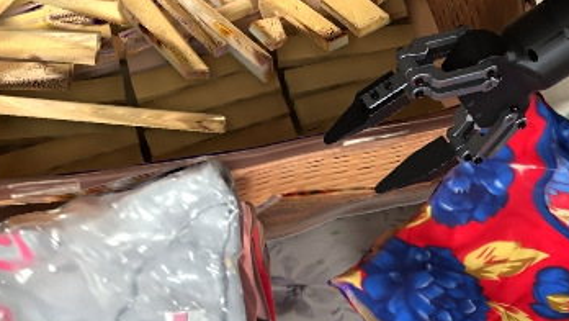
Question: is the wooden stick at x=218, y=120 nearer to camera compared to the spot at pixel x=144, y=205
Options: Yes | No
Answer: No

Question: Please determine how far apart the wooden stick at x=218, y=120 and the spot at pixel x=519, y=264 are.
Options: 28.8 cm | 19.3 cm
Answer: 28.8 cm

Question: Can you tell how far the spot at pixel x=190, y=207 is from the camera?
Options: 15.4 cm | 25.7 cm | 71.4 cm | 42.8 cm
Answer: 71.4 cm

